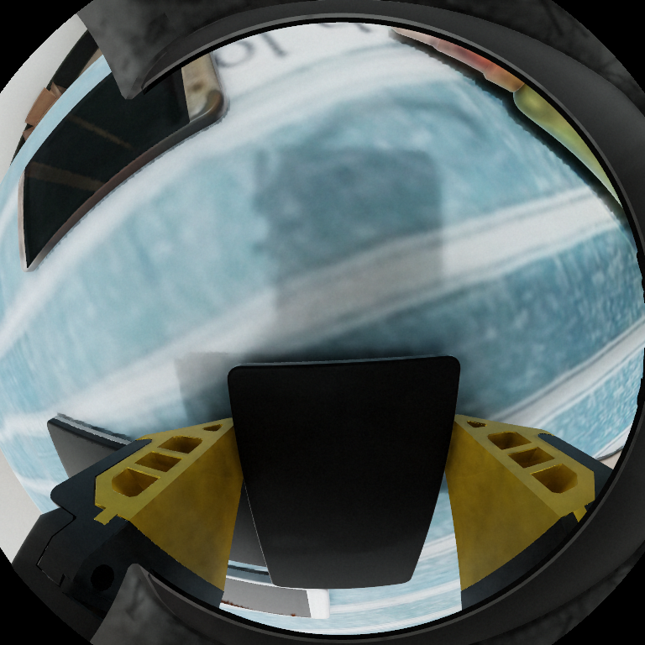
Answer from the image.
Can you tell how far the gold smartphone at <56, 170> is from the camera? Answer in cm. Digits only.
7.4
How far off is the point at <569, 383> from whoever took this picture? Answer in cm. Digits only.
8.6
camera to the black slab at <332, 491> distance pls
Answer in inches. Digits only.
3.3
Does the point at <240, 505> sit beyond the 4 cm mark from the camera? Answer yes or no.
Yes
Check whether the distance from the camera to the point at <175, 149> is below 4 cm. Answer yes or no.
No
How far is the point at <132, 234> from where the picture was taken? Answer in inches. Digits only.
3.4
